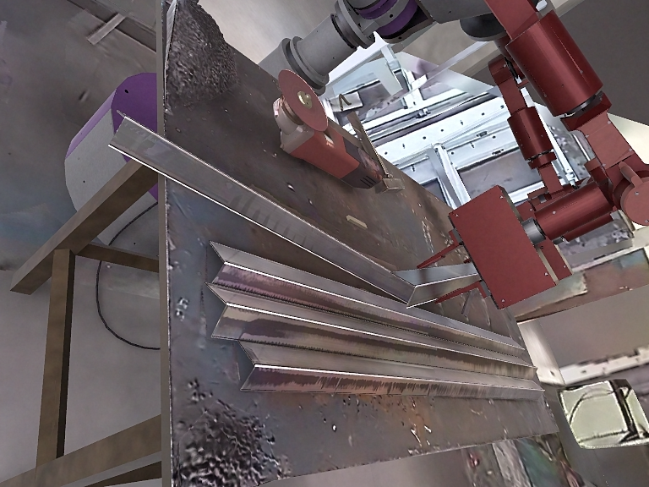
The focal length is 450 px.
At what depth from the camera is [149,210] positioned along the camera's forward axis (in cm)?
114.0

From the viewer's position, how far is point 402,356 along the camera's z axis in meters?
0.69

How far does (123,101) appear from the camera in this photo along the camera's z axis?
118.5 centimetres

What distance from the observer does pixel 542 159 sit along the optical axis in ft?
3.76

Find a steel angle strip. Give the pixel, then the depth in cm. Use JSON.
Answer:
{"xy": [335, 336], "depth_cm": 56.1}

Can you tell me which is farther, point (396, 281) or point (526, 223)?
point (396, 281)

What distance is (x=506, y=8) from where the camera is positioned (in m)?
0.51

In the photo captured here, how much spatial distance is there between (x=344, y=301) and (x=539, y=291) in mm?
269

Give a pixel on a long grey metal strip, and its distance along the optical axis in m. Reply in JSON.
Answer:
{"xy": [233, 194], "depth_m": 0.544}

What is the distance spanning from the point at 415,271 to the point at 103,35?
1603 mm

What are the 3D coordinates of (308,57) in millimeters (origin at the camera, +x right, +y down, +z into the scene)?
(-37, -442, 1070)

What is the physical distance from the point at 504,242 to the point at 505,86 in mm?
699

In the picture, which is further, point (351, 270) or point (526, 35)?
point (351, 270)

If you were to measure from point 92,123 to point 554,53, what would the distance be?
113.5 centimetres

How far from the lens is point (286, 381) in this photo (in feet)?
1.56

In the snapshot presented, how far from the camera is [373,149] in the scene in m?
0.99

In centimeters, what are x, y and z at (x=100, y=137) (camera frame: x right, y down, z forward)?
(-57.2, -27.0, 114.9)

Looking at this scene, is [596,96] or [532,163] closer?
[596,96]

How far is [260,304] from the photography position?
48.5cm

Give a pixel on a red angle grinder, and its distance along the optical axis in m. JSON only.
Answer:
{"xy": [291, 114], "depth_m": 0.669}
